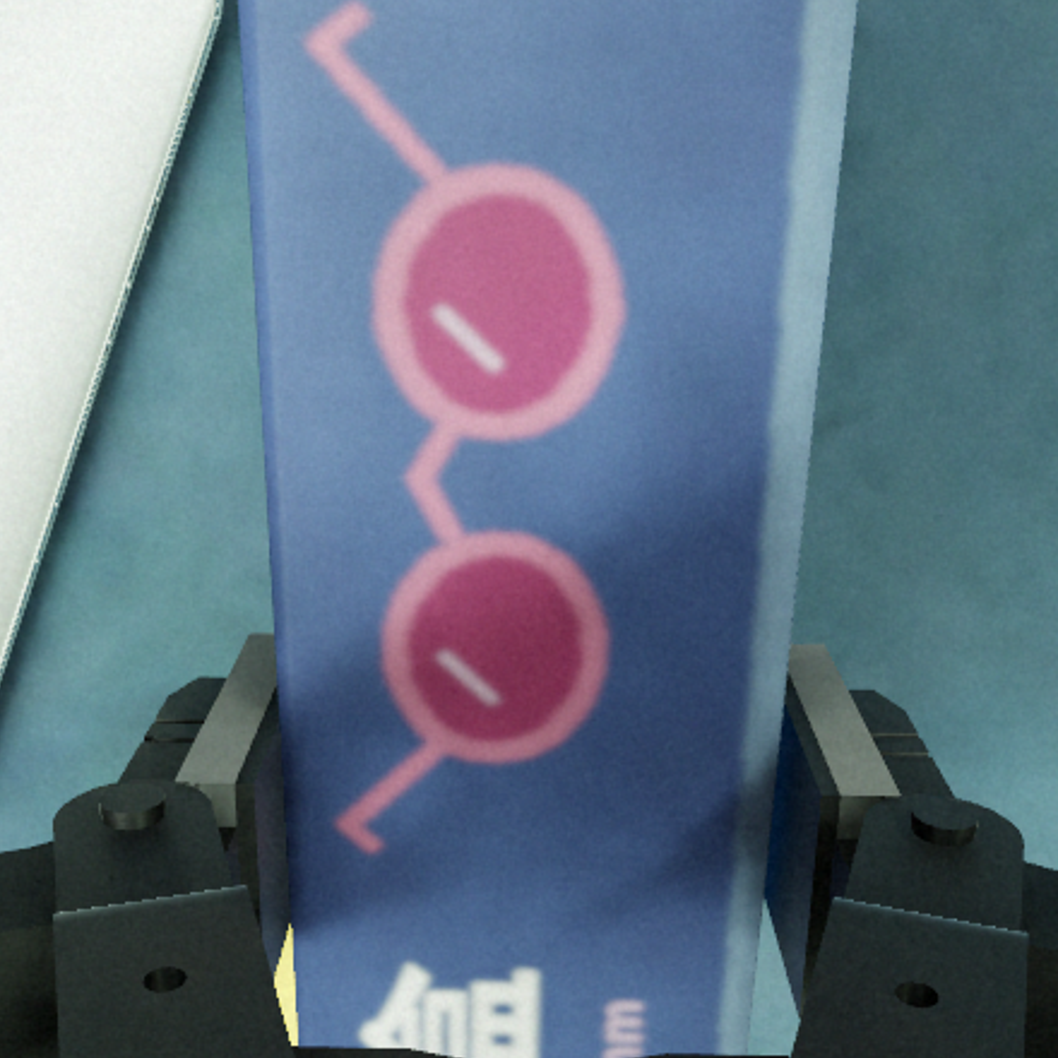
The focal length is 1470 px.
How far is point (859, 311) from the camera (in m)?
0.247
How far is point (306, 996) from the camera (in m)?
0.141
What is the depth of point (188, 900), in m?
0.093
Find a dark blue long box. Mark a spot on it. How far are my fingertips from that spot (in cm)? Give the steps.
Where the fingertips would meet: pixel (535, 738), depth: about 15.5 cm
Dark blue long box: pixel (587, 462), depth: about 12.2 cm
Ahead = object depth - fingertip depth = 12.2 - 15.5 = -3.3 cm
Right of the fingertips: about 0.4 cm
Down from the fingertips: about -2.6 cm
Total distance = sqrt(ahead^2 + right^2 + down^2) = sqrt((-3.3)^2 + 0.4^2 + (-2.6)^2) = 4.2 cm
